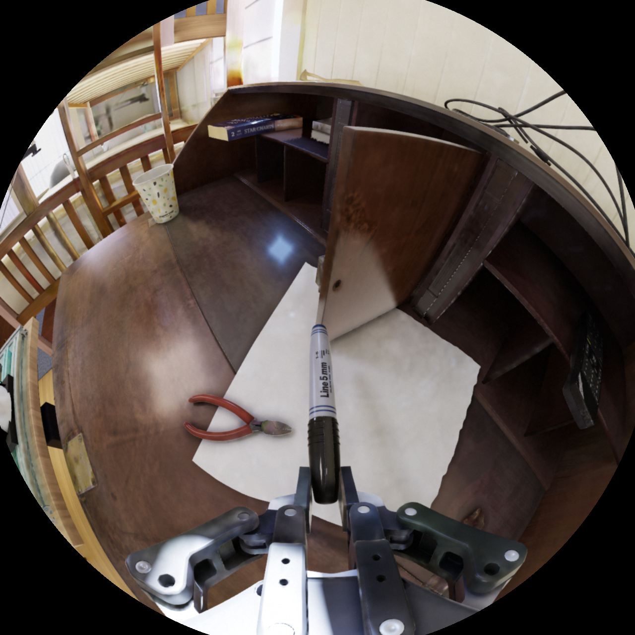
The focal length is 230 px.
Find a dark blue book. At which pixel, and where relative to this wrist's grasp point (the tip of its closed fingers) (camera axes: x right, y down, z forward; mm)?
(244, 125), offset (-149, -474, 216)

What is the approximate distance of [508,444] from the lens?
208 mm

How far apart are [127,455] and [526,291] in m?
0.486

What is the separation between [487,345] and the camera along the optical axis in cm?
28.7

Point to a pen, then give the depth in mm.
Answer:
(320,346), 174 mm

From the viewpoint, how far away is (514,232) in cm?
24.3

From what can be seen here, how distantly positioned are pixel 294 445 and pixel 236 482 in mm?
75

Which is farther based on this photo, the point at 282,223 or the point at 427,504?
the point at 282,223

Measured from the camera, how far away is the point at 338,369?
25.6cm

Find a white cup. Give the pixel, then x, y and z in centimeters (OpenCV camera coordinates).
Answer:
[152, 191], at (-32.0, -24.4, 32.1)

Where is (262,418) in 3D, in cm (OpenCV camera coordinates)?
(-5.8, 10.6, 22.2)

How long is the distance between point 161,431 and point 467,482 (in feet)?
1.201

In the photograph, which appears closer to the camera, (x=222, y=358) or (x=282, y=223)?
(x=222, y=358)

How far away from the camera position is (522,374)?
262 millimetres

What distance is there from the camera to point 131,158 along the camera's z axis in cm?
55.3

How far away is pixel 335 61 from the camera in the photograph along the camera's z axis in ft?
1.151

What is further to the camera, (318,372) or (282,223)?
(282,223)

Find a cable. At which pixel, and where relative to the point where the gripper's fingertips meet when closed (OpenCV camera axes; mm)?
(503, 133), offset (205, -303, 24)

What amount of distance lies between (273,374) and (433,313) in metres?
0.218

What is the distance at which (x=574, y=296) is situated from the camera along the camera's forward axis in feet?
0.619

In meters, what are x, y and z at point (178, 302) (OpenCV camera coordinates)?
(-0.201, -0.022, 0.292)
